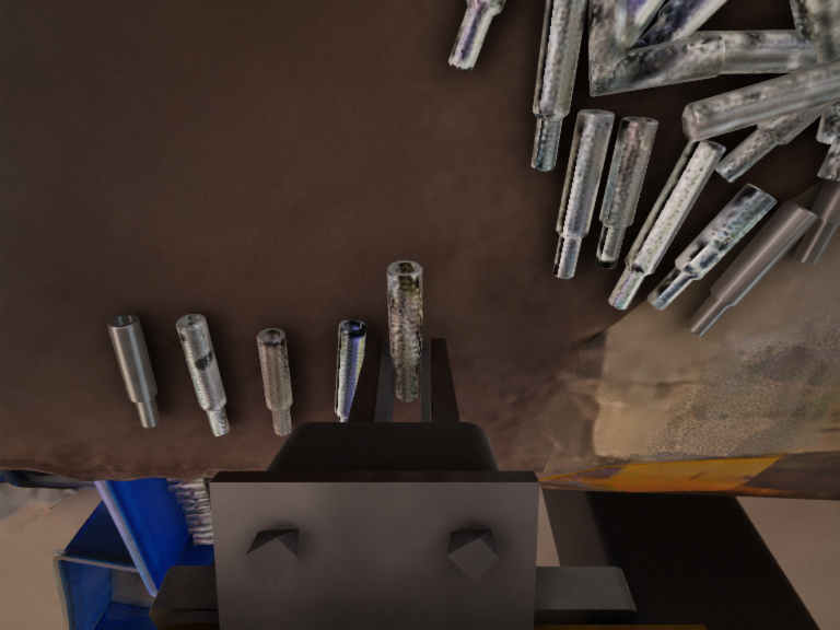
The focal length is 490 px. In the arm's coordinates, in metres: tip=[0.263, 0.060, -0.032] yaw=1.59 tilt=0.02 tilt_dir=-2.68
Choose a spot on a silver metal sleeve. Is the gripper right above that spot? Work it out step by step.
Silver metal sleeve: at (141, 376)
Spot straight below the gripper: (409, 319)
Offset right in the image ≈ -0.090 m
Offset up in the image ≈ -0.018 m
Image right, in the arm's axes = (cos(yaw), sin(yaw)) = (cos(1.59), sin(1.59)) = (-0.019, 1.000)
Image up, in the arm's axes = (-sin(yaw), cos(yaw)) = (-1.000, -0.019)
Move = offset right × image right + offset up × image up = -0.090 × (-0.019, 1.000) + (-0.018) × (-1.000, -0.019) = (0.020, -0.090) m
Goal = tip + move = (0.263, 0.060) + (0.020, -0.090) = (0.283, -0.030) m
Length of the move = √(0.020² + (-0.090)²) = 0.092 m
Lined up (within 0.02 m)? 0.092 ≥ 0.02, so no
